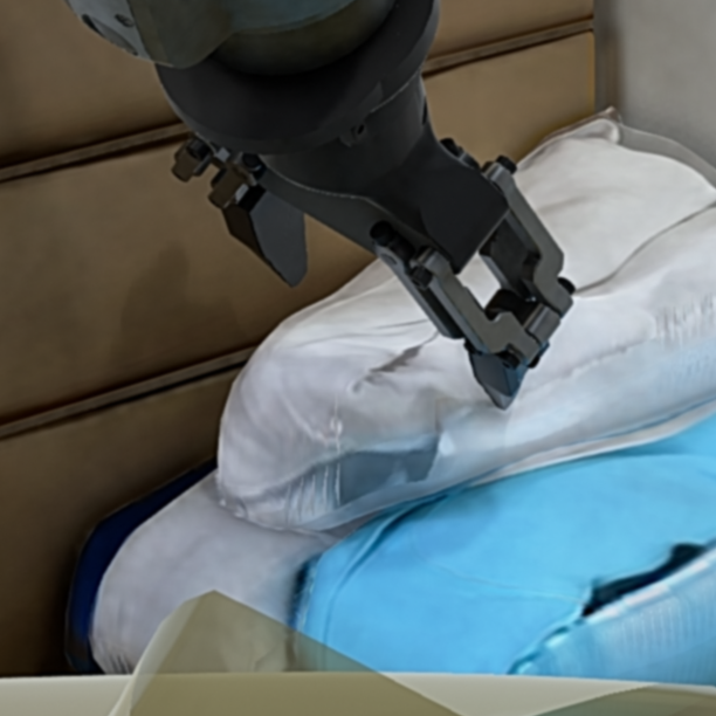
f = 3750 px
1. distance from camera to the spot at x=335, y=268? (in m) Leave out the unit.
1.193
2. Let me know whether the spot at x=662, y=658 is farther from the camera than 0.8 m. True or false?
True.
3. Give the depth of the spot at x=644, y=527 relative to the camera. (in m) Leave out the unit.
1.111
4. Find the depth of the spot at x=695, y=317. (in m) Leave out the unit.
1.169
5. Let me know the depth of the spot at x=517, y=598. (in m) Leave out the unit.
1.073
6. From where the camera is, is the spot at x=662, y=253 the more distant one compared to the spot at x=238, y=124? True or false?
True.
